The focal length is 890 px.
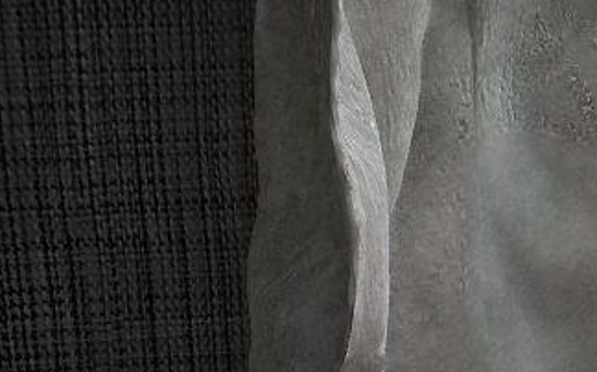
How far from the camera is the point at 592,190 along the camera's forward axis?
26.6 cm

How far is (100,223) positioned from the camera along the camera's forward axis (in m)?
0.277

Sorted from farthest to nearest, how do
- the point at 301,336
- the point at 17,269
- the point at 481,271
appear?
the point at 17,269, the point at 481,271, the point at 301,336

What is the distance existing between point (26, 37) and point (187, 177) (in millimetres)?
60

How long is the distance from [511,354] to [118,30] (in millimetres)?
151

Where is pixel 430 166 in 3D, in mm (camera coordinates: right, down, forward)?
(37, -5, 248)

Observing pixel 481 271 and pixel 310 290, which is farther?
pixel 481 271

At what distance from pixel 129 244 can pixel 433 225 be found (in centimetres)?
9.5

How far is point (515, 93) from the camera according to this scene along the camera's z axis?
0.260m

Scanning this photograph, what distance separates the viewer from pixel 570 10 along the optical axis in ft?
0.852

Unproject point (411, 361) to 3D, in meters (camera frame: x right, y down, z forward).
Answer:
(0.032, 0.050, 0.249)

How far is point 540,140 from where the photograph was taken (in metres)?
0.264

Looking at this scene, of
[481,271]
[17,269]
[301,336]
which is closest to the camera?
[301,336]

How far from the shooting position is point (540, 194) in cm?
26.4

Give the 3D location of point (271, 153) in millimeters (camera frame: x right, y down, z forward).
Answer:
(-6, -7, 201)

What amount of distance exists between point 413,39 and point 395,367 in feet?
0.298

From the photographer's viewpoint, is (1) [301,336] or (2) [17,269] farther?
(2) [17,269]

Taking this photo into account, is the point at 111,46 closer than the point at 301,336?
No

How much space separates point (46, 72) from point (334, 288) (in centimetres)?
13.5

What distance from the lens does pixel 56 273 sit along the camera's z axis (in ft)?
0.913

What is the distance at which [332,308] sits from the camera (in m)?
0.175

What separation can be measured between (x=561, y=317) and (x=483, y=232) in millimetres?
42

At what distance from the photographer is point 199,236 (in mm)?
278
